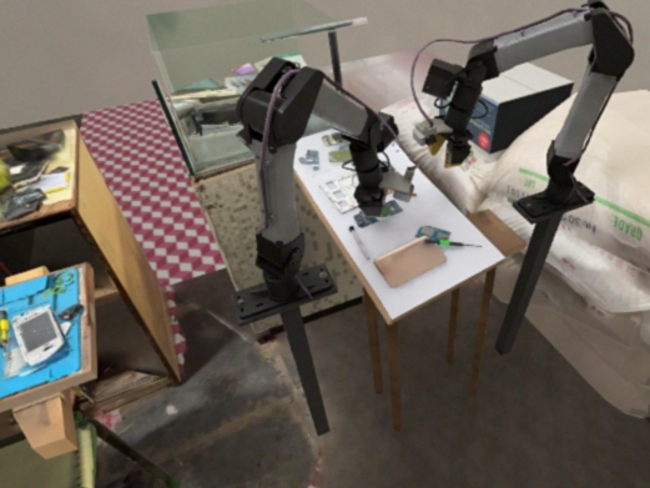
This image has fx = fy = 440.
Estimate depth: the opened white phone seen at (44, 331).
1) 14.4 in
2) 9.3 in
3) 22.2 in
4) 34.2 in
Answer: 4
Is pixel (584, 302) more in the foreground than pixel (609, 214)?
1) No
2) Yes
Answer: 1
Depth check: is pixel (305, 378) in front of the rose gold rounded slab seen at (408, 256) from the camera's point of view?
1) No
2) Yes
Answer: 1
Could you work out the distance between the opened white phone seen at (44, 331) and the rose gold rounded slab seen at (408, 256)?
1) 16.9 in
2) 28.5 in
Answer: 2
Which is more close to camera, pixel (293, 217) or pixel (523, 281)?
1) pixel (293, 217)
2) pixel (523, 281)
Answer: 1
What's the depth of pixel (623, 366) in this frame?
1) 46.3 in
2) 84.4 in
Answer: 1
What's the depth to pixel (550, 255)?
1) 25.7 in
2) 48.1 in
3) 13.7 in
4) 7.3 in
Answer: 2
